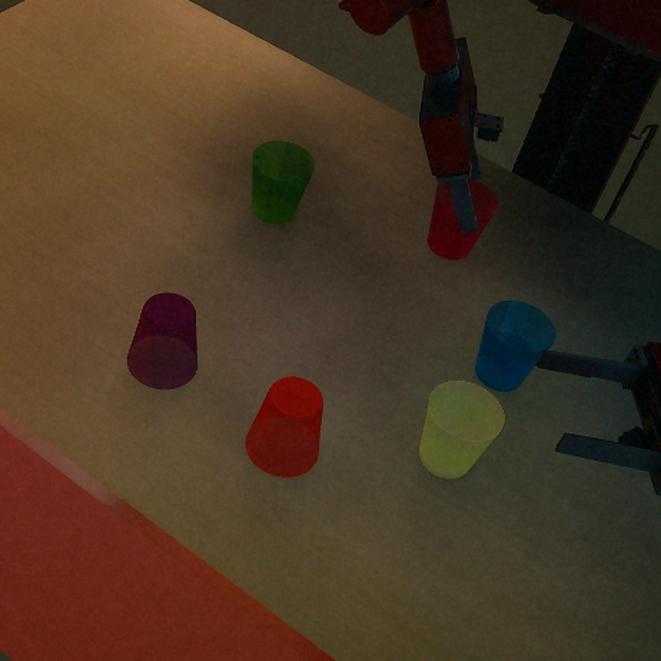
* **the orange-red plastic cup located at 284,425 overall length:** 10.2 cm
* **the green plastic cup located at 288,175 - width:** 7.0 cm
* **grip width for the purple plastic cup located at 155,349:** 6.9 cm
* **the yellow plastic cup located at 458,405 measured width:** 9.9 cm
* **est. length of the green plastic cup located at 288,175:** 10.0 cm
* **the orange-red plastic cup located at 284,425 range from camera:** 105.6 cm
